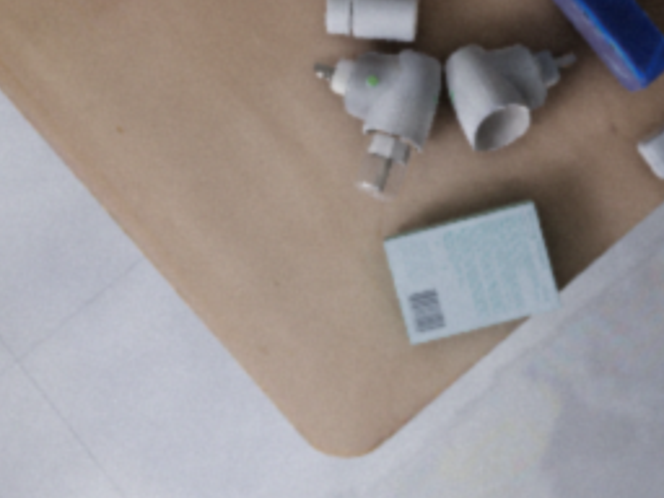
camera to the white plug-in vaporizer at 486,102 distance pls 78.8 cm
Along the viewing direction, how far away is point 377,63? 81.5 cm
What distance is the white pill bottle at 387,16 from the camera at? 81.6 cm
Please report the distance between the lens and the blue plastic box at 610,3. 77.6 cm
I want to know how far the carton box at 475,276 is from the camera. 82.8 cm
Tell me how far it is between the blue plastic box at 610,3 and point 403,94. 13.9 cm
